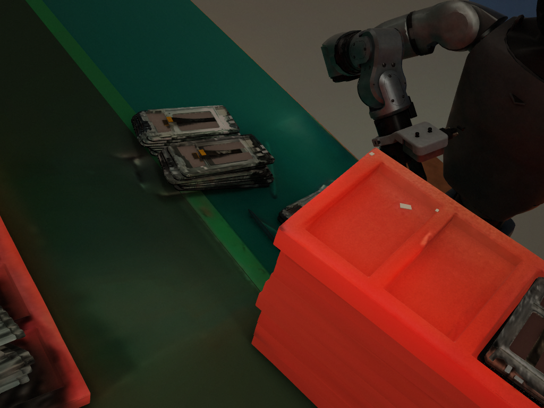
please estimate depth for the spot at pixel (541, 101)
88.5 cm
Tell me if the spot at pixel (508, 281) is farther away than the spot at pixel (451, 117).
no
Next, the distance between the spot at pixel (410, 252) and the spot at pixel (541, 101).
32.8 cm
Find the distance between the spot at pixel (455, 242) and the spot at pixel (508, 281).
7.3 cm
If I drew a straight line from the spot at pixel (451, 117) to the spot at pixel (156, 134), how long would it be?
45.7 cm
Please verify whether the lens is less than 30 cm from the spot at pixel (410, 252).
no
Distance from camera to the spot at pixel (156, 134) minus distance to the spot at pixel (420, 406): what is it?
34.1 cm
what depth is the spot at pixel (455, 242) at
75.4 cm
